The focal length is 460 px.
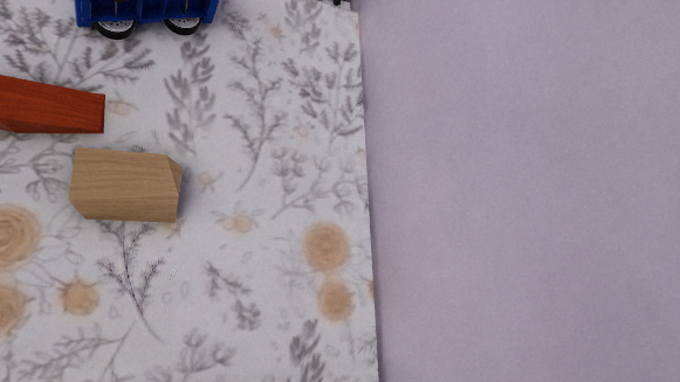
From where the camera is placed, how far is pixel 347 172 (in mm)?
382

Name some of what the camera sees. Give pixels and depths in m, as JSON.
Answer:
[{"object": "thick wooden block", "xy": [145, 193], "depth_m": 0.285}, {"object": "reddish brown block", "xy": [32, 97], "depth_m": 0.287}]

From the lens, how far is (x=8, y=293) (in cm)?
26.3

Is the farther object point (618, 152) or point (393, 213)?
point (393, 213)

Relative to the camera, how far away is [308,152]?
37.3cm

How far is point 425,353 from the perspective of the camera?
11.69 inches

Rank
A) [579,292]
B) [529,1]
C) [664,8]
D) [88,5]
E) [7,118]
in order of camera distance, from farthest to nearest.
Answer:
[88,5]
[7,118]
[529,1]
[579,292]
[664,8]

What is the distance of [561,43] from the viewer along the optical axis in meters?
0.220

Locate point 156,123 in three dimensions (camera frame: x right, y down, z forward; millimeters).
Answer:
(-130, -48, 329)

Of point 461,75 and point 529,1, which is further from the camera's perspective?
point 461,75

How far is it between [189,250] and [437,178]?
17.2 centimetres

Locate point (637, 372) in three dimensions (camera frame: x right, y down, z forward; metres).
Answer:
(0.113, 0.069, 0.173)

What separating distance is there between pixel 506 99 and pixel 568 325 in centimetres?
12.1

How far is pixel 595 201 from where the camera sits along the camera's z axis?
195 mm

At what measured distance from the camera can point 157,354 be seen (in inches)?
11.13

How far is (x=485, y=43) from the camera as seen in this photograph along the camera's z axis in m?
0.272

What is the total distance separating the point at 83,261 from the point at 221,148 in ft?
0.381

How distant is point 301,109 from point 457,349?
0.729ft
